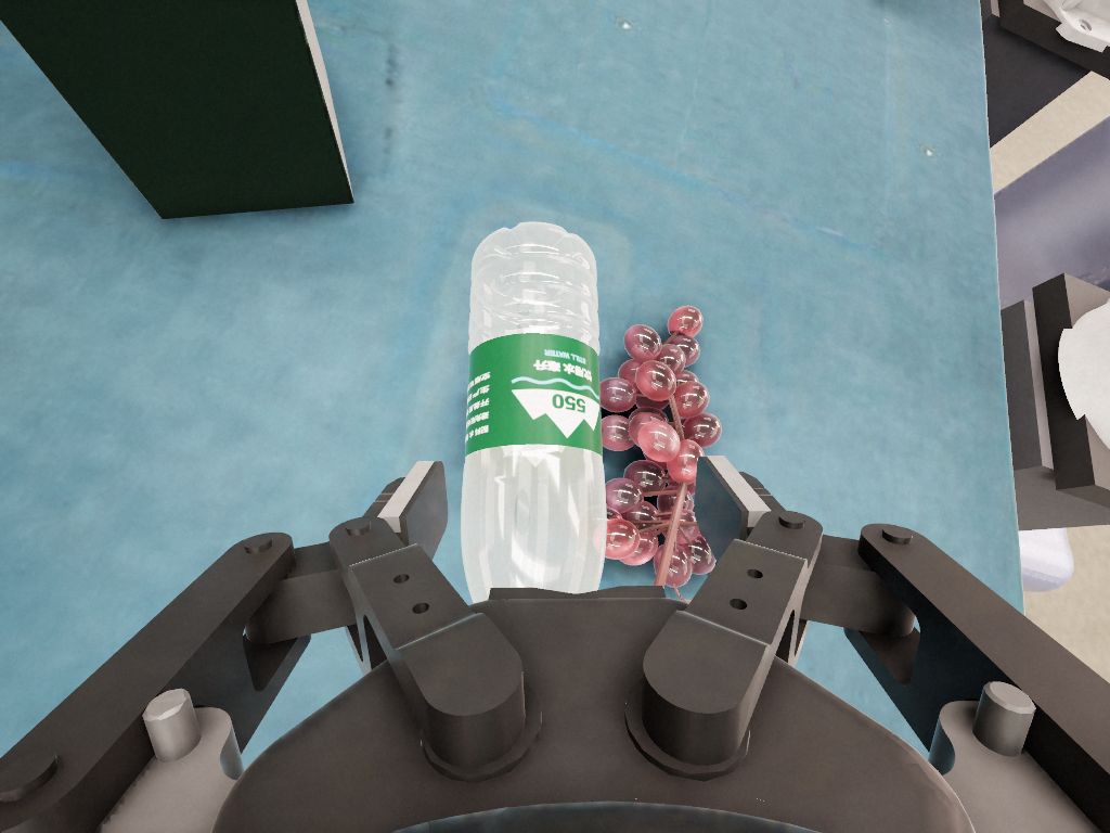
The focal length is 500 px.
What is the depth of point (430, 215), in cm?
29.3
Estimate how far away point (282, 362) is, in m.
0.25
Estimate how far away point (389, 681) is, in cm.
6.9
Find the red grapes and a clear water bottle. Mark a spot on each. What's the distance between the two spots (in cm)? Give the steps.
Red grapes: pixel (688, 552), depth ≈ 25.1 cm
Clear water bottle: pixel (551, 331), depth ≈ 21.7 cm
Gap across the image ≈ 12.6 cm
Depth gap = 25.1 - 21.7 = 3.4 cm
Straight-line distance = √(gap across the image² + depth gap²) = √(12.6² + 3.4²) = 13.1 cm
